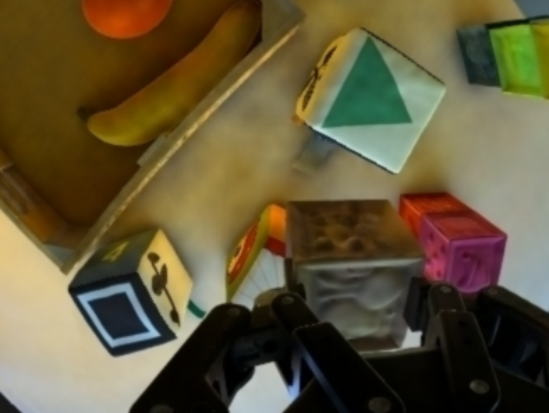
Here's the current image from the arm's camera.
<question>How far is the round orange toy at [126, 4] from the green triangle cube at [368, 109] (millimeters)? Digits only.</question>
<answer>182</answer>
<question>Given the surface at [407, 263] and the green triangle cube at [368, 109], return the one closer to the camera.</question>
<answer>surface at [407, 263]</answer>
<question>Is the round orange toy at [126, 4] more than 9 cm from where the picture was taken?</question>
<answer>Yep</answer>
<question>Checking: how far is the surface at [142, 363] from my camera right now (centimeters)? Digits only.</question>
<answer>39.1</answer>
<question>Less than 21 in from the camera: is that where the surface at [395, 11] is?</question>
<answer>Yep</answer>
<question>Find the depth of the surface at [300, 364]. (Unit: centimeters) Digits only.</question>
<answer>9.4</answer>
